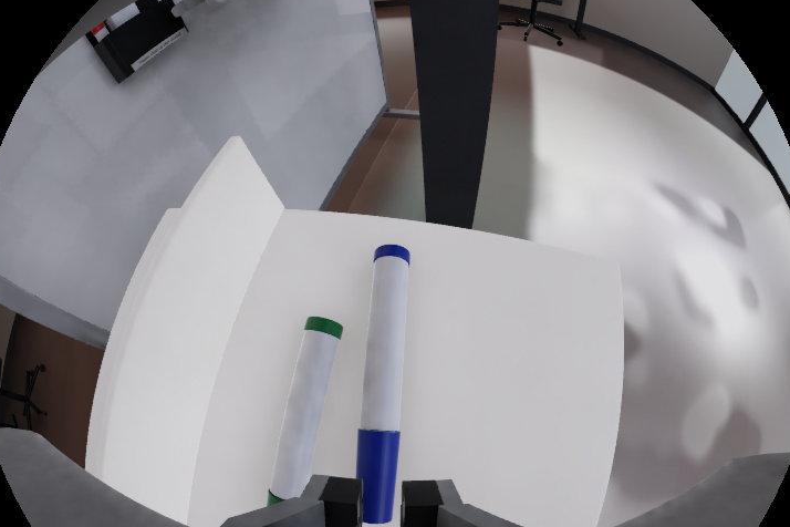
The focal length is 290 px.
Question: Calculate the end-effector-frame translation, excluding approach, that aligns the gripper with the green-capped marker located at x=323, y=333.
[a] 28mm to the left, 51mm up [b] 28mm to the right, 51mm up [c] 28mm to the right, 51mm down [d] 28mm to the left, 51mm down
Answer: a

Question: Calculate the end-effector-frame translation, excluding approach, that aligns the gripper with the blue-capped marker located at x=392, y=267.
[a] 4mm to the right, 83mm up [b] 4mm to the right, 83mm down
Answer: a

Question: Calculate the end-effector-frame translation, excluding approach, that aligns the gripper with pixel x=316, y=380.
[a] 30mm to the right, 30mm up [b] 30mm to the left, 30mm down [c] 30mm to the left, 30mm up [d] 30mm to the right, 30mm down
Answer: c

